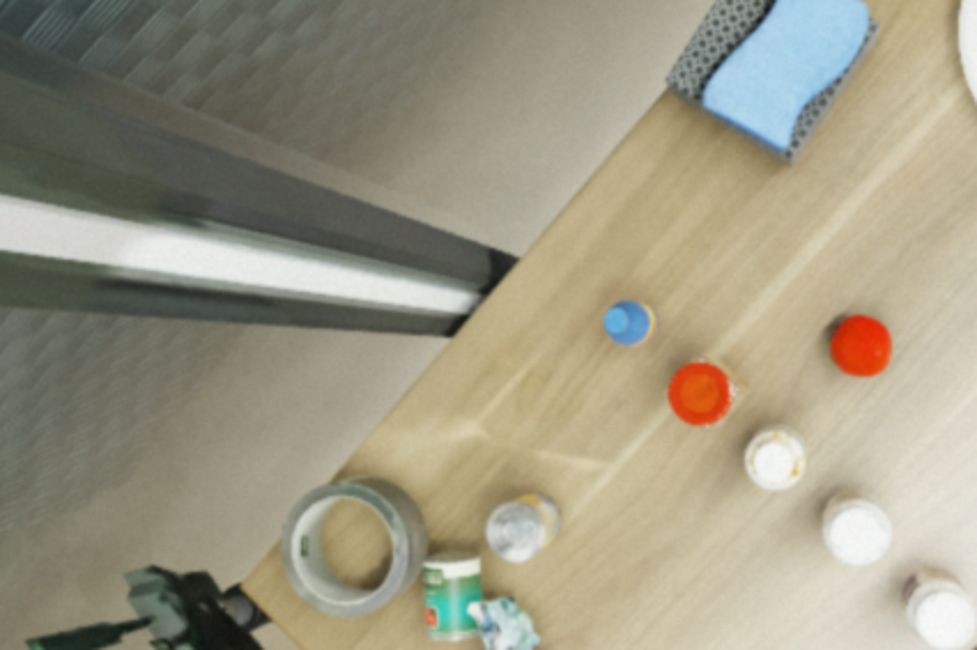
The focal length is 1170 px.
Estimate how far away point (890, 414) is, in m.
0.870
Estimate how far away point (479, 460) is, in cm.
93.6
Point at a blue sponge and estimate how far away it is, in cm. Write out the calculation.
Position in the image: (768, 86)
Endpoints: (752, 32), (827, 85)
Apparent size = sqrt((827 - 752)^2 + (85 - 32)^2) = 92 px
Real size: about 6.3 cm
Distance from the camera = focal length * real size / apparent size = 1170 * 6.3 / 92 = 80.1 cm
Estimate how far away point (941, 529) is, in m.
0.865
